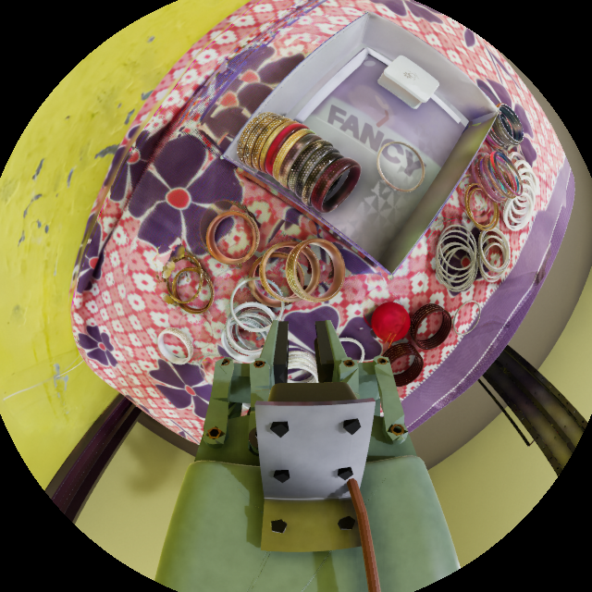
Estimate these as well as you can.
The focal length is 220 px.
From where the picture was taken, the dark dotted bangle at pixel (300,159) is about 16.9 cm away.
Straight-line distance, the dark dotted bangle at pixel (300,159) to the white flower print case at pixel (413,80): 20.1 cm.
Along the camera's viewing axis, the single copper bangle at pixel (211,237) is 25.0 cm out.
